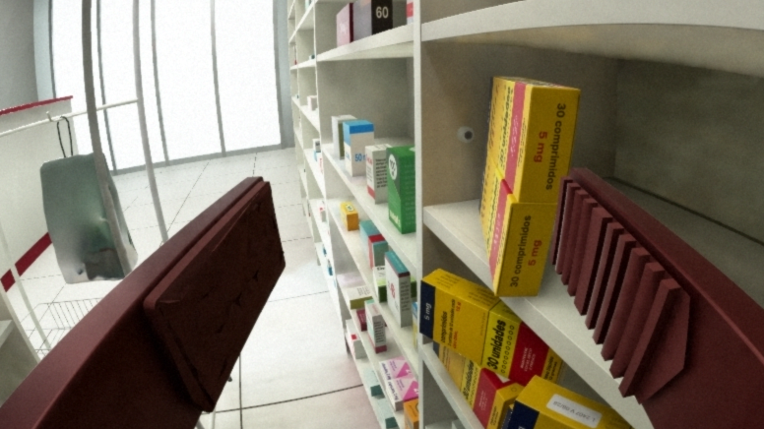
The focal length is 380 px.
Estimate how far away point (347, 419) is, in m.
0.901
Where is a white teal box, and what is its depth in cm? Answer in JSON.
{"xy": [399, 285], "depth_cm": 45.1}
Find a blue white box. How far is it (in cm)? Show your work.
Pixel: (357, 130)
Edge pixels: (357, 121), (361, 175)
Size in pixels = sqrt((361 - 357)^2 + (175 - 121)^2) = 54 px
True size ≈ 9.2 cm
Depth = focal length * true size / size in pixels = 380 * 9.2 / 54 = 64.7 cm
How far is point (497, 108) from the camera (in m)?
0.226
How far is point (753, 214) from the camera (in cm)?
22.7
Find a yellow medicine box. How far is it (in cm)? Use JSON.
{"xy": [519, 241], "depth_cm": 17.2}
